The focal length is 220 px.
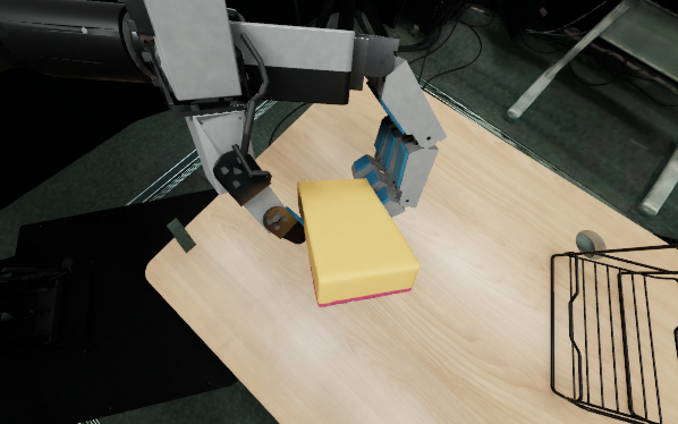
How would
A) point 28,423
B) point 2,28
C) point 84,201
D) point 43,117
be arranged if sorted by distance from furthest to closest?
1. point 84,201
2. point 43,117
3. point 28,423
4. point 2,28

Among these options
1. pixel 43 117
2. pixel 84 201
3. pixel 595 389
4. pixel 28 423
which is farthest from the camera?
pixel 84 201

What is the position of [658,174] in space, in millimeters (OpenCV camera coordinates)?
(1598, -189, 1156)

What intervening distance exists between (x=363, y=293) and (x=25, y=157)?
5.249 feet

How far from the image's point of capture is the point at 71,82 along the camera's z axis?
887 millimetres

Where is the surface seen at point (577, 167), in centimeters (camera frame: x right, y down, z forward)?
(120.0, -22.4, 115.2)

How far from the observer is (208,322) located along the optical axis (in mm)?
339

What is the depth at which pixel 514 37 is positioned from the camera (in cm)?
133.9

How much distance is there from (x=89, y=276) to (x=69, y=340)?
0.151 meters

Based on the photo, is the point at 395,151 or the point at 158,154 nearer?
the point at 395,151

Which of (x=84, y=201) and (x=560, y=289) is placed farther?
(x=84, y=201)

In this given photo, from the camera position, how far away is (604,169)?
1153 mm

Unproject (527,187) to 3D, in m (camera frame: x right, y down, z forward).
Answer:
(0.340, -0.044, 0.411)

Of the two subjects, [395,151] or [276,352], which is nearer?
[395,151]

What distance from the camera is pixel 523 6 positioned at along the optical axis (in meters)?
1.265

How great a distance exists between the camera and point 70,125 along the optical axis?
97.0 cm

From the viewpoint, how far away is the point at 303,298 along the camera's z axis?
35.1 cm

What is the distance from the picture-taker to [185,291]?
13.76 inches

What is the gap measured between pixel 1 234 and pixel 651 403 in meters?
2.063

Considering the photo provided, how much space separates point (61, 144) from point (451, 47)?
2.076 metres

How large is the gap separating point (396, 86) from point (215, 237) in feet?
1.174

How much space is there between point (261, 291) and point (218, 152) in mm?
291

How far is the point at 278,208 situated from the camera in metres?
0.152
